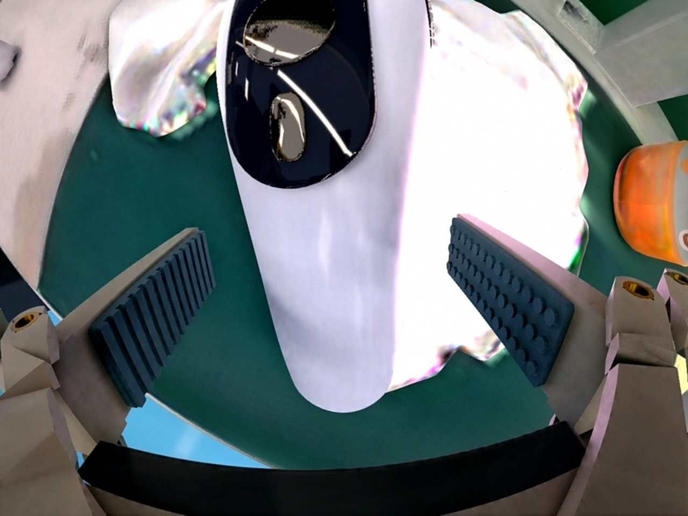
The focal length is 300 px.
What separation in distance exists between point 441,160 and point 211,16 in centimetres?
12.5

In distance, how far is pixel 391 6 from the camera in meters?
0.060

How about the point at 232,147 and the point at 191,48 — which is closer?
the point at 232,147

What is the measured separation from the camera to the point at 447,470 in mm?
19

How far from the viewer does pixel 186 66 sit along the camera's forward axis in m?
0.105

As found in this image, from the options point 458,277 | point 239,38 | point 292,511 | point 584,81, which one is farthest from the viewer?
point 584,81

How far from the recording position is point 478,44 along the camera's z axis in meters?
0.105

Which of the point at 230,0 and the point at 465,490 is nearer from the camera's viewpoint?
the point at 465,490

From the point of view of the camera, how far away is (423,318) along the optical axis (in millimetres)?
130

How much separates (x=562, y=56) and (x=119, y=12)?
0.796 feet

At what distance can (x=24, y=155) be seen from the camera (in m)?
0.113

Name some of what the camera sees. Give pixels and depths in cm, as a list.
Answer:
- white handheld appliance (355, 137): 6.4 cm

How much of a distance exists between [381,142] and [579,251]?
12.3cm

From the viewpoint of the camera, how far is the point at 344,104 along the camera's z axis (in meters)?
0.062

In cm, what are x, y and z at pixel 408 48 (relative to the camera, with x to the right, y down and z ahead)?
(1.7, -5.5, 6.5)

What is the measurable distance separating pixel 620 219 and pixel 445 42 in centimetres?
13.6

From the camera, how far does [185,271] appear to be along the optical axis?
0.236 ft

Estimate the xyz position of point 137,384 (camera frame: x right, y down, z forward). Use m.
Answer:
(-0.039, 0.024, 0.045)
